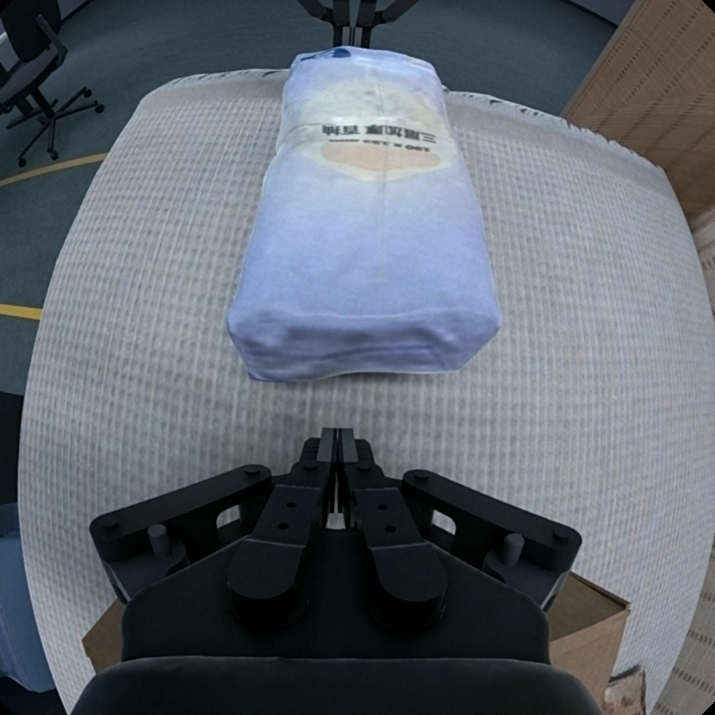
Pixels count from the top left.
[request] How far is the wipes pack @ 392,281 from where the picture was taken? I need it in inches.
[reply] 4.8
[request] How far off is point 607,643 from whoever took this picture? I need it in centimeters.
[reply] 8.9
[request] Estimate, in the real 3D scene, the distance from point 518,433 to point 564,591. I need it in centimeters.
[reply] 11.1
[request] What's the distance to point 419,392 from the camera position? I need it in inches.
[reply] 8.4
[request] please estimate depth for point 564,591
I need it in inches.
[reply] 5.0
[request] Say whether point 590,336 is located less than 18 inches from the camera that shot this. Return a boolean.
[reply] True
